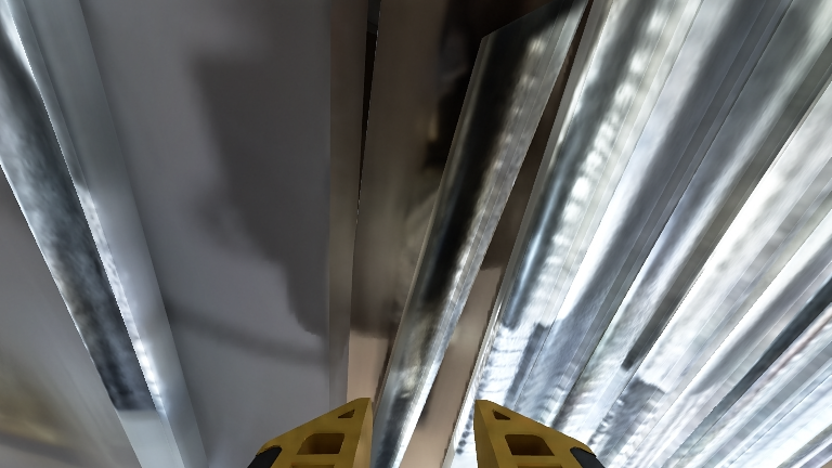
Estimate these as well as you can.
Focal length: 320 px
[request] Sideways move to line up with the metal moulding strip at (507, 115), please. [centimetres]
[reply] right by 3 cm
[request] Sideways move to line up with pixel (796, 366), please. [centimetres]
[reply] right by 17 cm
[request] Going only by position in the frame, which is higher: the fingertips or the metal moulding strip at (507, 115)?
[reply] the metal moulding strip at (507, 115)
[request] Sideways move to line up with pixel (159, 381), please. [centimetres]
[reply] left by 11 cm
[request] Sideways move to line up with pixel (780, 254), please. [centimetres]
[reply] right by 14 cm
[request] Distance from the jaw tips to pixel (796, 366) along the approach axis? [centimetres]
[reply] 3 cm
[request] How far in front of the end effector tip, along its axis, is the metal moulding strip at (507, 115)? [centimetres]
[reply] 3 cm
